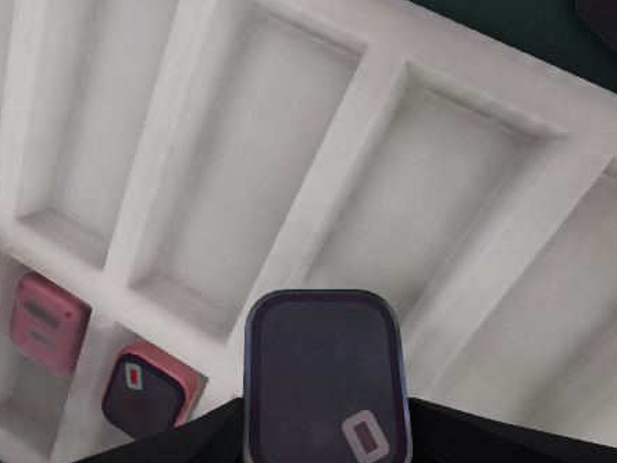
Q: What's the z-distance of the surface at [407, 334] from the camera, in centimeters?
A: 16.1 cm
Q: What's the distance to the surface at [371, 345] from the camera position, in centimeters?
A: 10.8 cm
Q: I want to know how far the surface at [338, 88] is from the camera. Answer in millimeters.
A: 156 mm
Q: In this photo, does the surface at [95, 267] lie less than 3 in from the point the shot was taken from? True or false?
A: False
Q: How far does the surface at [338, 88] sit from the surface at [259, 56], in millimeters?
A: 32 mm
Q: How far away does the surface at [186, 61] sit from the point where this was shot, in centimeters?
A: 14.0 cm
